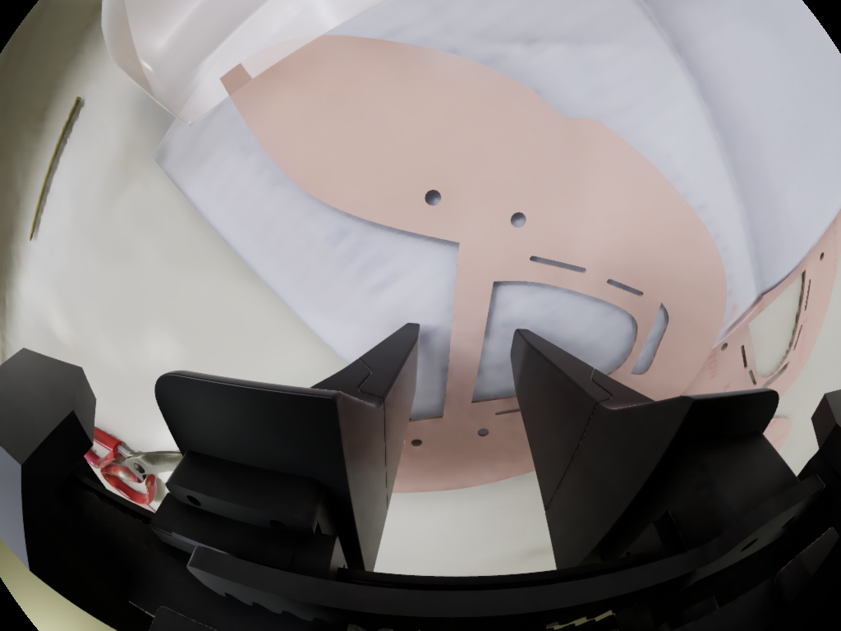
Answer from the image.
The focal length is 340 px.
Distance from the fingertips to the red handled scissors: 246 mm.
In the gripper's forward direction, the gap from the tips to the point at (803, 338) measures 10 mm.
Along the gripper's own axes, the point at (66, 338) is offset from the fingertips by 258 mm left, 20 mm down and 16 mm forward.
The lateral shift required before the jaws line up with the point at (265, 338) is 79 mm left.
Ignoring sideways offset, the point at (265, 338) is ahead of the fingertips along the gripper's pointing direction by 15 mm.
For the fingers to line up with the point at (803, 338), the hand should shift 225 mm right.
